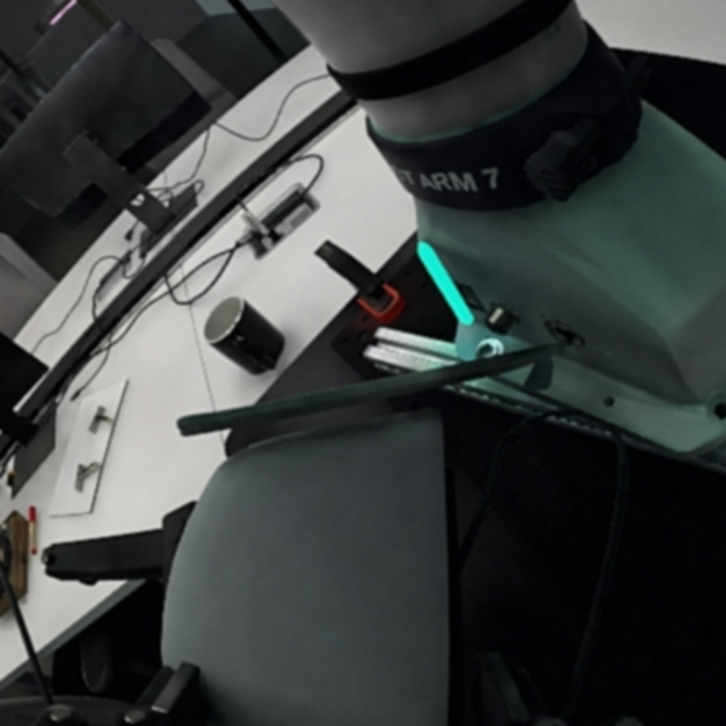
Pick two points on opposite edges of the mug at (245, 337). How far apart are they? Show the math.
True size ≈ 8.2 cm
Opposite edges: (228, 359), (263, 315)
Apparent size = sqrt((263 - 228)^2 + (359 - 315)^2) = 56 px
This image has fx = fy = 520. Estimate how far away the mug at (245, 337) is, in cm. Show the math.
Distance = focal length * true size / apparent size = 520 * 8.2 / 56 = 76.1 cm
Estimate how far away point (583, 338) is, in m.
0.225
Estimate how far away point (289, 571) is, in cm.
14.9
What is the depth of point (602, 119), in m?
0.163
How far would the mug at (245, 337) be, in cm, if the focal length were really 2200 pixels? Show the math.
Distance = focal length * true size / apparent size = 2200 * 8.2 / 56 = 322.1 cm
